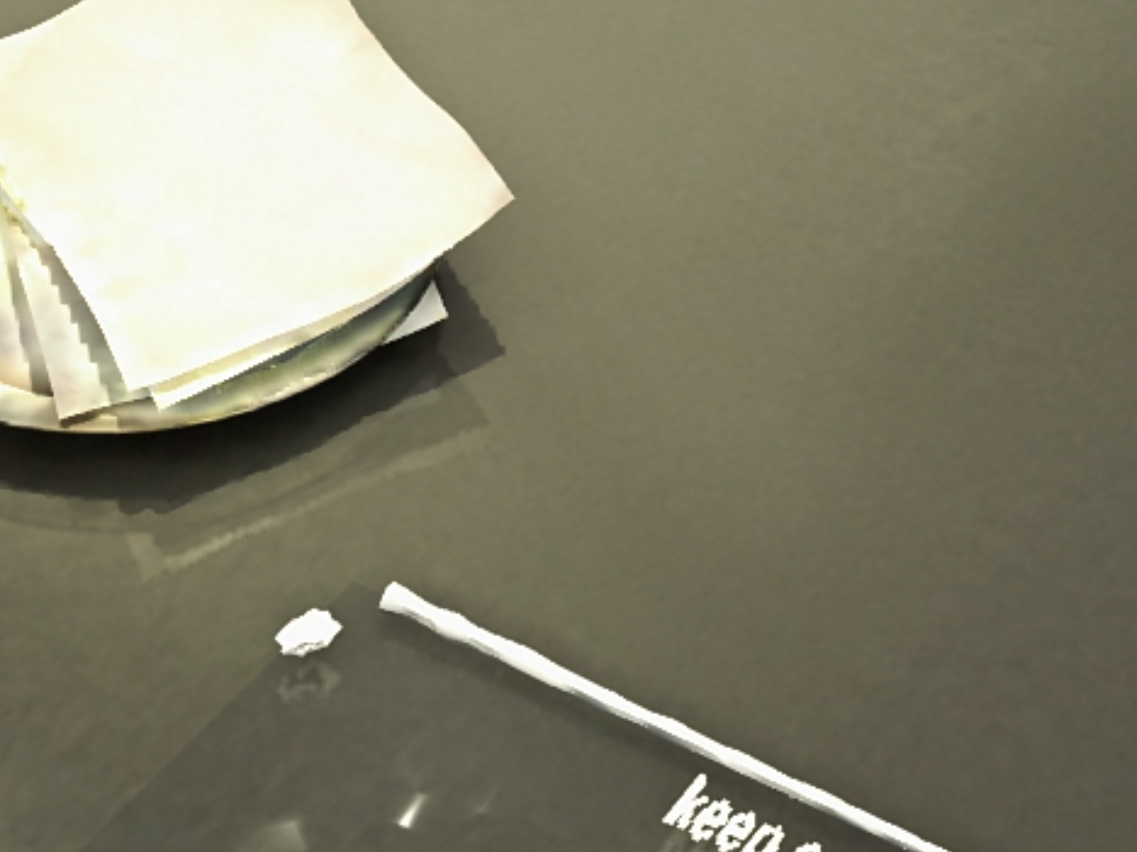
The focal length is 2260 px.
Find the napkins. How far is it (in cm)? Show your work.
Location: (303, 186)
Edges: (17, 258), (398, 70)
Span in the image = √((398 − 17)² + (258 − 70)²) = 425 px
Real span ≈ 13.8 cm
Distance = focal length × real span ÷ span in the image = 2260 × 13.8 ÷ 425 = 73.4 cm
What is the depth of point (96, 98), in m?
0.739
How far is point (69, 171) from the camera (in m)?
0.710
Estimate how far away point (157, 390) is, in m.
0.630
